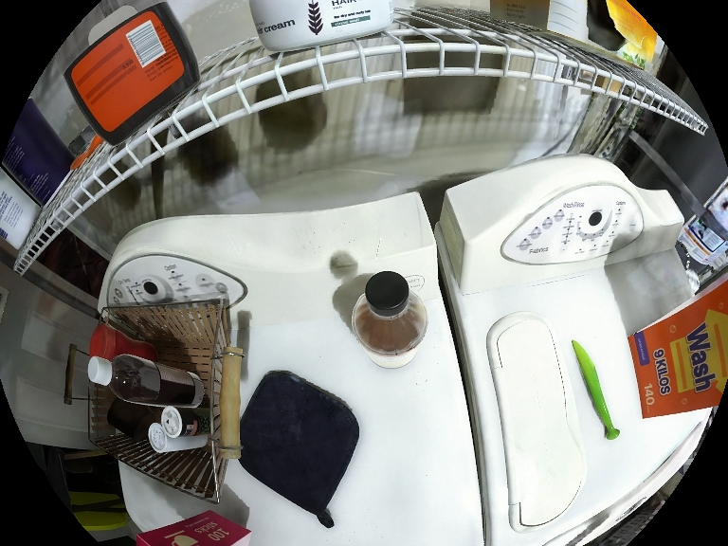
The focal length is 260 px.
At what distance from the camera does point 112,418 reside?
0.23 metres

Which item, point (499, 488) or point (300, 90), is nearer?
point (300, 90)

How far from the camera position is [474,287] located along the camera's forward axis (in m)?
0.35

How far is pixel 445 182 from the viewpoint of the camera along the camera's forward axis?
0.67m

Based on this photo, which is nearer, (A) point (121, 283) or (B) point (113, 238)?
(A) point (121, 283)

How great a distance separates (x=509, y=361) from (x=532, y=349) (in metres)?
0.04

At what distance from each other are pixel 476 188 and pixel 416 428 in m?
0.33

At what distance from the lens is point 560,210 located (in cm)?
27.4

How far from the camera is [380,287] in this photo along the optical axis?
174mm

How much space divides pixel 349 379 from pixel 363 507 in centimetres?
18.4

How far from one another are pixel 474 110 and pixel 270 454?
0.73 m

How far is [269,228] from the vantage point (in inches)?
13.46

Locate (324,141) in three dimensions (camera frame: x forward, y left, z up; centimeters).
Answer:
(50.3, 8.4, 27.9)

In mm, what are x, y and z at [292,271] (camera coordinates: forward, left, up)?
(319, 90, 2)

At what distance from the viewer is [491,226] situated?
29.3 cm

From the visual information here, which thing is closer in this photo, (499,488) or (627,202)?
(499,488)

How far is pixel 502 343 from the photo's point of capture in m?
0.31
